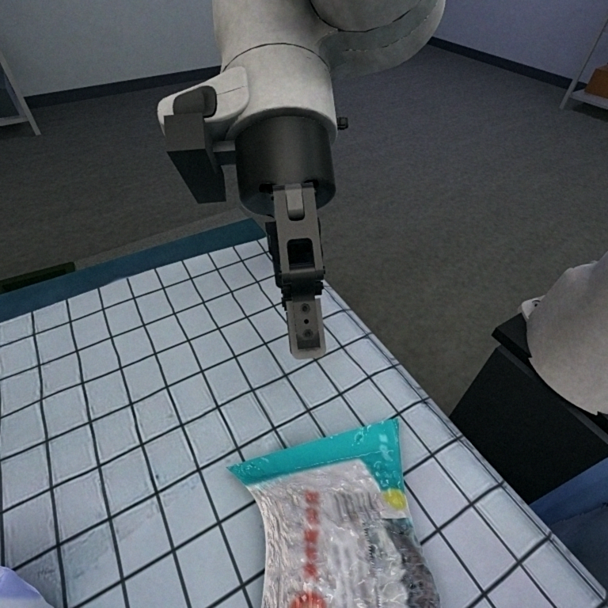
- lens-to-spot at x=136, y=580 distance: 10.9 inches
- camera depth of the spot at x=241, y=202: 11.2 inches
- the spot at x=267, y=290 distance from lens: 19.0 inches
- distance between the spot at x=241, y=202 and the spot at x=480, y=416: 16.6 inches
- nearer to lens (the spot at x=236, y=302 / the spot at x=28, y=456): The spot at x=28, y=456
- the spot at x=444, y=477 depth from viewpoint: 13.0 inches
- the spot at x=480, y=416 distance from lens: 19.7 inches
